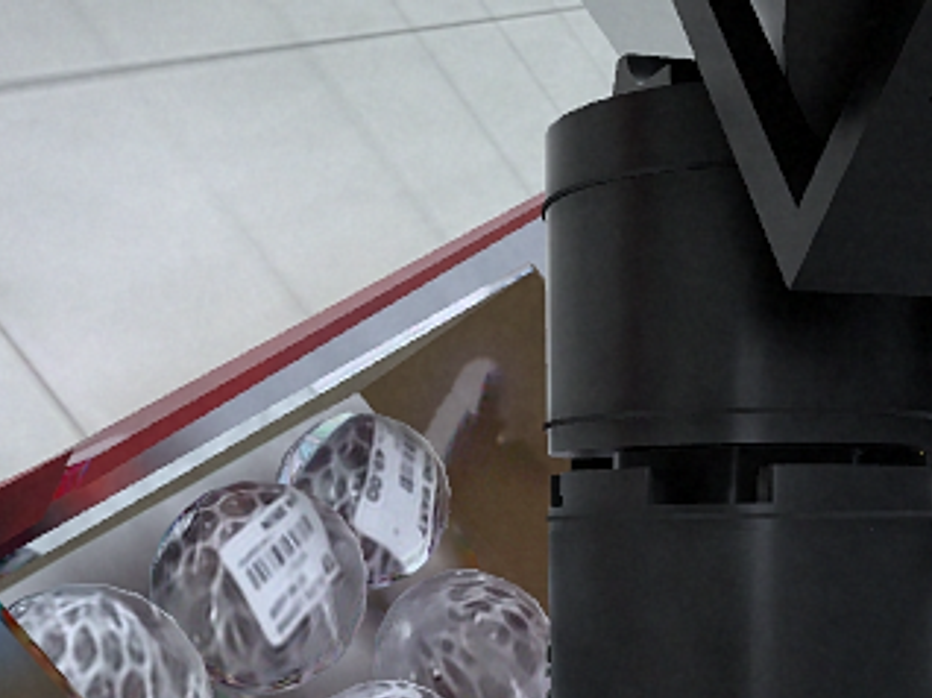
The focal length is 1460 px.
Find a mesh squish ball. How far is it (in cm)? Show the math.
Position in the image: (288, 596)
Edge pixels: (199, 497), (327, 670)
Span in pixels = sqrt((327 - 199)^2 + (670 - 497)^2) = 215 px
Physical span: about 5.1 cm
Distance from the camera = focal length * physical span / span in pixels = 1460 * 5.1 / 215 = 34.6 cm
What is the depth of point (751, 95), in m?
0.17
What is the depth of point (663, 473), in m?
0.20
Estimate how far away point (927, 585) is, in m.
0.20
